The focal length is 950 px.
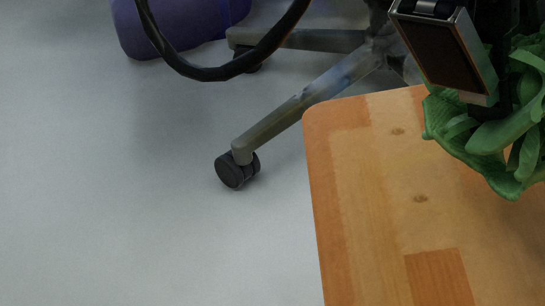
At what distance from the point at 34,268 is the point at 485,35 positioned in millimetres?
1176

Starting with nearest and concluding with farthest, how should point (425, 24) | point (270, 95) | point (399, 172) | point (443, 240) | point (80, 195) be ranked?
point (425, 24)
point (443, 240)
point (399, 172)
point (80, 195)
point (270, 95)

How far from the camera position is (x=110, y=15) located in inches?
87.58

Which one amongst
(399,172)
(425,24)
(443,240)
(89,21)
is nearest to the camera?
(425,24)

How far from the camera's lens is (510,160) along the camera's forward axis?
1.482 ft

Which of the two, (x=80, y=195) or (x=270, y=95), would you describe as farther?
(x=270, y=95)

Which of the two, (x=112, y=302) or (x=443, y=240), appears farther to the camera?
(x=112, y=302)

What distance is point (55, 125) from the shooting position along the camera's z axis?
6.082 ft

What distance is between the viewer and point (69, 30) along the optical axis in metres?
2.197

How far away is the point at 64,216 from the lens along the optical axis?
1599 millimetres

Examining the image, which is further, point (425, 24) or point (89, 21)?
point (89, 21)

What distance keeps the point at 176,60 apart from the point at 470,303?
0.231 m

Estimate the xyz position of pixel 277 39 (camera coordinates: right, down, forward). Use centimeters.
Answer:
(0.2, -3.5, 29.5)

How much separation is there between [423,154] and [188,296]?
83.9 centimetres

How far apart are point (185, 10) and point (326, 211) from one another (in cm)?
141.7

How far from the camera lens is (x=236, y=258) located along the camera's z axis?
4.700ft

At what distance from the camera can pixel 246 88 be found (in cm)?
184.2

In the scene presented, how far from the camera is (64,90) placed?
6.446ft

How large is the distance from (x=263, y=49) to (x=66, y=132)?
1575 millimetres

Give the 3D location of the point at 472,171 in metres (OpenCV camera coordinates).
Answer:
(0.122, 0.011, 0.577)

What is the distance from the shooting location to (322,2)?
209.0 centimetres

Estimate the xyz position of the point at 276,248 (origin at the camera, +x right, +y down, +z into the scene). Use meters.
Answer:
(0.007, 0.145, 1.435)

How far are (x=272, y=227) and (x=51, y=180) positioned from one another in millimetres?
457
